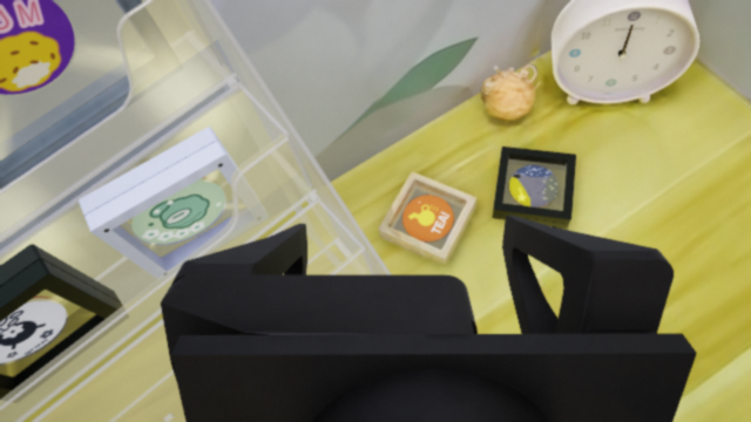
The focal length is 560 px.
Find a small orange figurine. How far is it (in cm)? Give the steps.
Position in the image: (509, 94)
Edge pixels: (481, 95), (534, 91)
Apparent span = √((534 - 481)² + (95 - 91)²) = 53 px
Physical span ≈ 5.1 cm
Depth = focal length · physical span / apparent span = 560 · 5.1 / 53 = 53.9 cm
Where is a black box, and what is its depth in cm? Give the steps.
Position in the image: (525, 184)
Edge pixels: (497, 181), (573, 191)
Apparent span = √((573 - 497)² + (191 - 181)²) = 77 px
Physical span ≈ 6.7 cm
Depth = focal length · physical span / apparent span = 560 · 6.7 / 77 = 48.7 cm
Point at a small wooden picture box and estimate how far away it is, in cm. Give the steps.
Position in the image: (435, 223)
Edge pixels: (394, 200), (462, 234)
Apparent span = √((462 - 394)² + (234 - 200)²) = 76 px
Physical span ≈ 6.9 cm
Depth = focal length · physical span / apparent span = 560 · 6.9 / 76 = 50.8 cm
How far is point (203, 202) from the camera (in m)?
0.281
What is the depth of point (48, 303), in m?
0.261
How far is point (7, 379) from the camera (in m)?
0.276
